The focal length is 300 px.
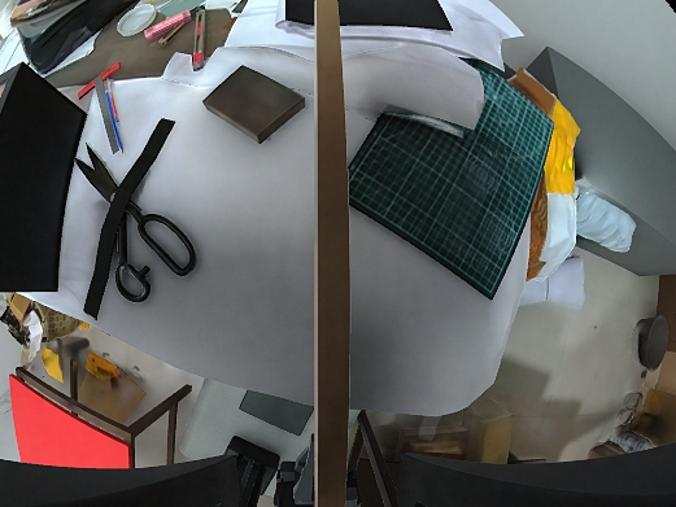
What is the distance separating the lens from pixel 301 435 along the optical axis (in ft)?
2.57

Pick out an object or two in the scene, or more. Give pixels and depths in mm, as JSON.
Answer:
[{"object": "brown panel", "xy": [334, 162], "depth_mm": 58}, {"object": "dark brown block", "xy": [235, 96], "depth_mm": 301}, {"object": "black scissors", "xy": [144, 219], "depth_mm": 292}, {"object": "black framed box", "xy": [24, 165], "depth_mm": 205}, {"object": "white paper", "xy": [428, 83], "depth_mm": 292}]

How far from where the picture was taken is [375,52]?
30.6 centimetres

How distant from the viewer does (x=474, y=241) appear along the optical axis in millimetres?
321

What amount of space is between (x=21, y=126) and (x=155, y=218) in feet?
0.72

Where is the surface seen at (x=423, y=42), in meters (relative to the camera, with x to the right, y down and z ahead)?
(0.108, -0.257, 0.300)

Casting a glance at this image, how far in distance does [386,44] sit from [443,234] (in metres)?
0.23

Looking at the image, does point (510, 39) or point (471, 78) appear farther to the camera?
point (510, 39)

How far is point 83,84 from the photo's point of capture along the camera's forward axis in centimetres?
31.5

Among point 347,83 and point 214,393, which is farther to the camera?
point 214,393

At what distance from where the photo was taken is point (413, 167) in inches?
12.74

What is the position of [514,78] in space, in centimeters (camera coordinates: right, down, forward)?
(37.2, -36.5, 49.0)

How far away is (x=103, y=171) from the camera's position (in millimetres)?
295

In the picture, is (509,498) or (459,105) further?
(459,105)

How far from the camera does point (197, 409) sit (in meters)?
0.77

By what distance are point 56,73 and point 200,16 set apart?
0.31 metres

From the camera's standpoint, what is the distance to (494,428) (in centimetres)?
83.3

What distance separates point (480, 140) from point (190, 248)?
362mm
